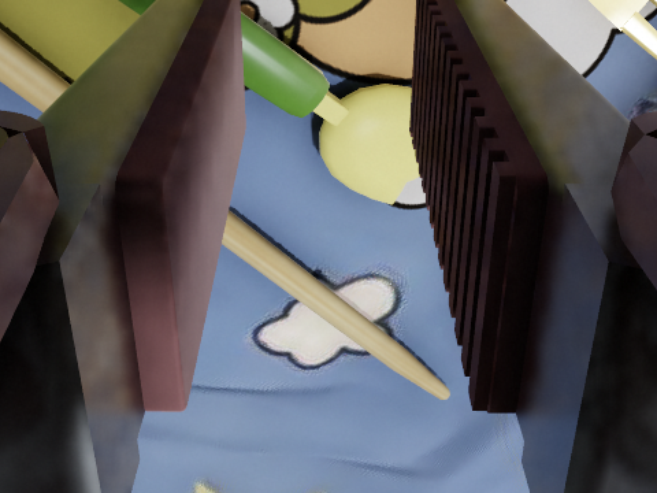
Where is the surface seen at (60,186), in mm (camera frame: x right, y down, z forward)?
(-16, -3, 50)

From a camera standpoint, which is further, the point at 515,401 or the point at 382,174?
the point at 382,174

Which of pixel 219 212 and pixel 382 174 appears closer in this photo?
pixel 219 212

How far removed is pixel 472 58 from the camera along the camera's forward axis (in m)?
0.075

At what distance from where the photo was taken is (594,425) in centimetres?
4.7

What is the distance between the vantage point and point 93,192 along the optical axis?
4.9 centimetres

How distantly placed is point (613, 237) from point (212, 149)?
0.043 meters

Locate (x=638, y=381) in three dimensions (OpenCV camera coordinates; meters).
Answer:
(0.016, 0.007, 0.045)

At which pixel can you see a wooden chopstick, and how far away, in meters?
(258, 252), 0.169 meters

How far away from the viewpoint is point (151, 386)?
0.061m

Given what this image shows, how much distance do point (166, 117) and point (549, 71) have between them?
0.101ft

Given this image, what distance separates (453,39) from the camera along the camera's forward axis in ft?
0.262

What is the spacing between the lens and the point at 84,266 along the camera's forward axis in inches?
1.84

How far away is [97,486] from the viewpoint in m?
0.050

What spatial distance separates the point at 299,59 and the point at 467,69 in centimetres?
7.4

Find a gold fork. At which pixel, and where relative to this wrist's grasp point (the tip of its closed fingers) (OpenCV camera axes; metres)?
(616, 15), offset (0.054, -0.020, 0.054)

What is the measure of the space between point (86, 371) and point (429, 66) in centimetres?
5.6

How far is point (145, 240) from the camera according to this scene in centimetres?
5.5

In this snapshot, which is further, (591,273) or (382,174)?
(382,174)
